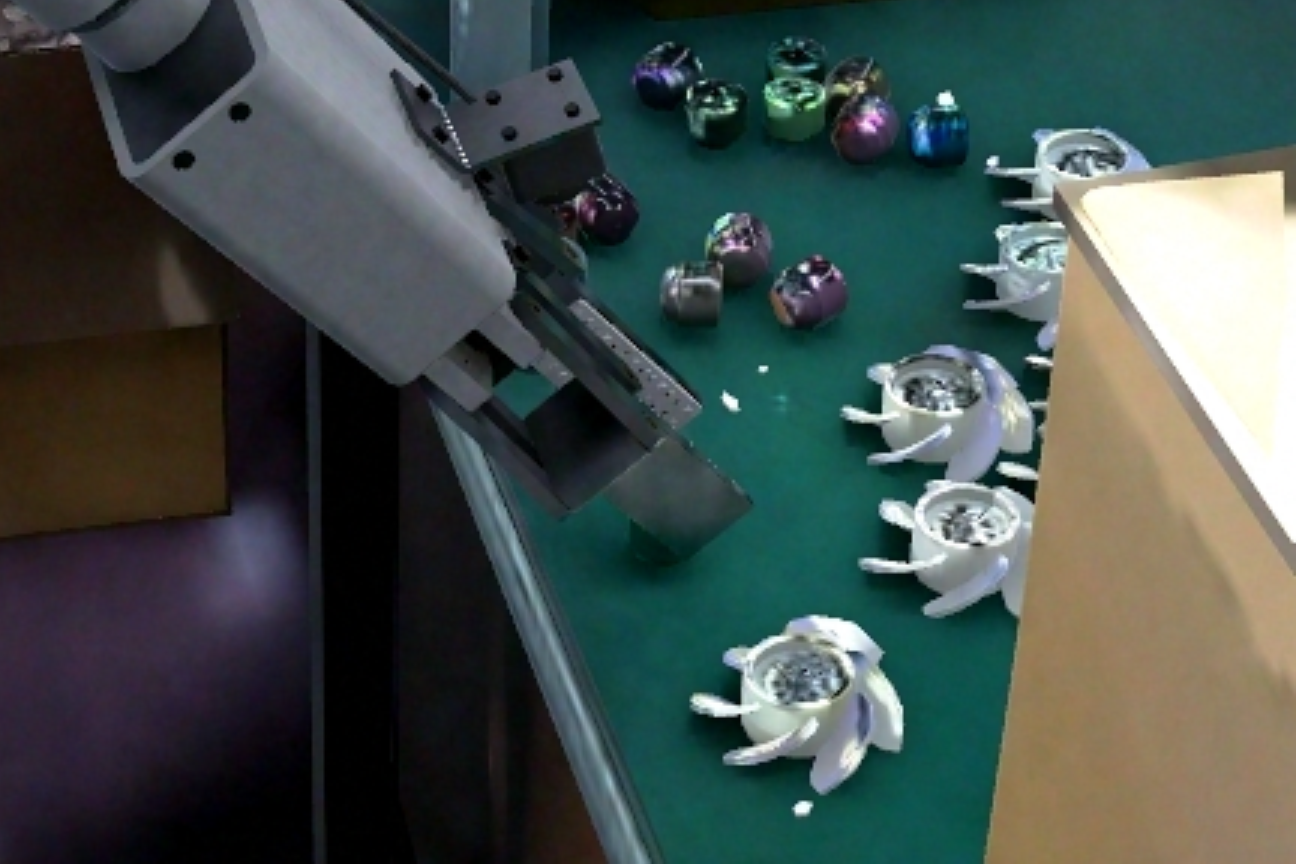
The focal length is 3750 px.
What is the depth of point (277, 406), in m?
2.251
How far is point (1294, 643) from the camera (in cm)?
46.5
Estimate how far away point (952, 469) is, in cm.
102.2
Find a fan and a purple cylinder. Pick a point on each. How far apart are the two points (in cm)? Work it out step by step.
Fan: at (976, 406), depth ≈ 102.1 cm
Purple cylinder: at (817, 304), depth ≈ 106.5 cm
Offset across the image ≈ 4.8 cm
Depth offset = 106.5 - 102.1 = 4.4 cm
Straight-line distance = √(offset across the image² + depth offset²) = √(4.8² + 4.4²) = 6.5 cm
